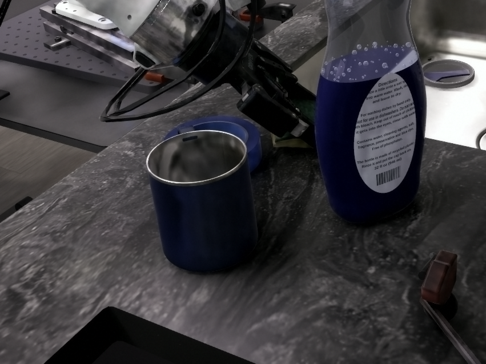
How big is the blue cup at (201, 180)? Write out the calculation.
True span ≈ 13.7 cm
Endpoints: (190, 125), (219, 270)
Span in pixels = √((219 − 190)² + (270 − 125)²) = 148 px
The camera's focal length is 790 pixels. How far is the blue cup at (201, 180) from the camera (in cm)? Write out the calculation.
Depth = focal length × true span / span in pixels = 790 × 13.7 / 148 = 73.1 cm
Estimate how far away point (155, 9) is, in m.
0.758
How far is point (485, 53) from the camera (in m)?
1.356
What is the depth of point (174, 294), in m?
0.675
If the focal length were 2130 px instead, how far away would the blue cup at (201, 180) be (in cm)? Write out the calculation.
Depth = focal length × true span / span in pixels = 2130 × 13.7 / 148 = 197.2 cm
